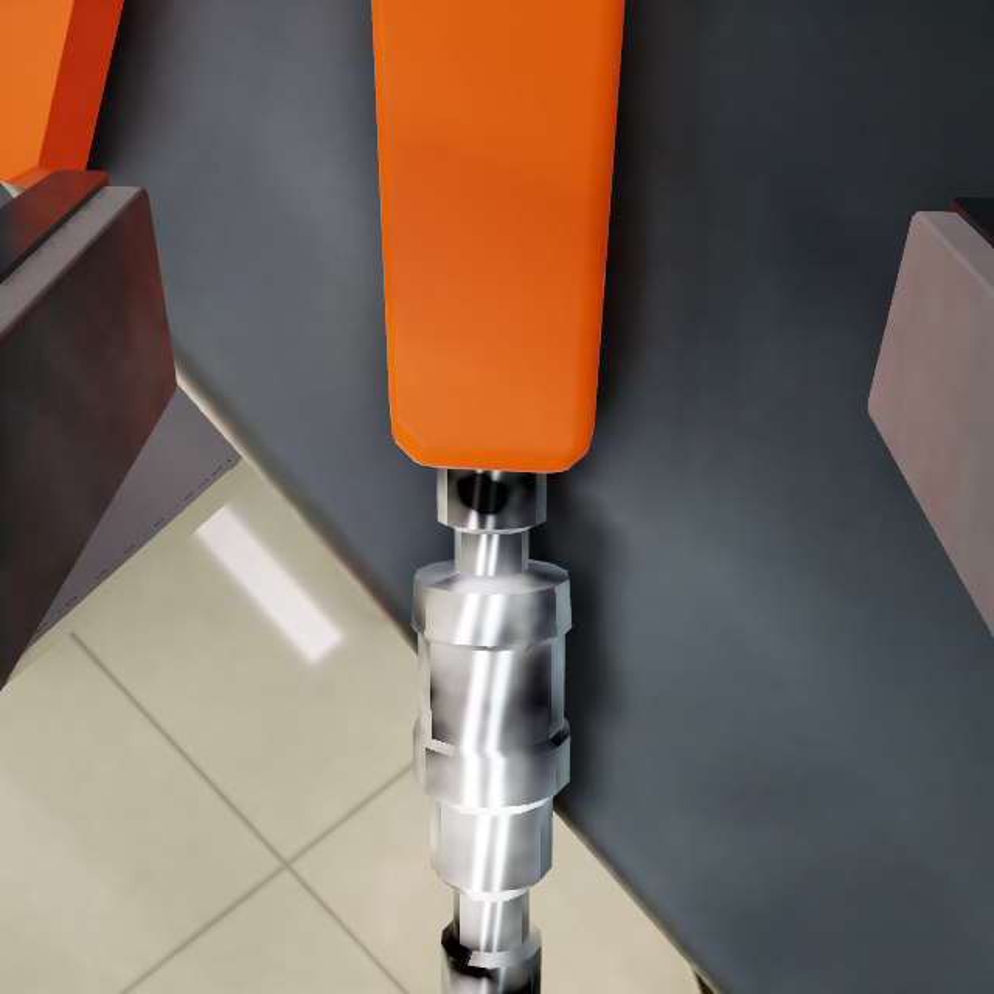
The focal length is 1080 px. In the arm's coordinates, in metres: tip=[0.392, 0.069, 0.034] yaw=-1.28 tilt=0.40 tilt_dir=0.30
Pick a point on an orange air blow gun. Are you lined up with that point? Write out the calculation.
Orange air blow gun: pixel (525, 303)
Going straight down, the gripper lands at: (521, 303)
Gap right in the image ≈ 0.001 m
Gap up in the image ≈ 0.000 m
Image right, in the arm's axes = (cos(yaw), sin(yaw)) = (cos(-1.28), sin(-1.28)) = (0.287, -0.958)
Image up, in the arm's axes = (-sin(yaw), cos(yaw)) = (0.958, 0.287)
Move = gap right * image right + gap up * image up = 0.001 * (0.287, -0.958) + 0.000 * (0.958, 0.287) = (0.000, -0.001) m
Goal = tip + move = (0.392, 0.069) + (0.000, -0.001) = (0.392, 0.068) m
Length of the move = sqrt(0.000^2 + (-0.001)^2) = 0.001 m
Lined up (within 0.02 m)? 0.001 < 0.02, so yes
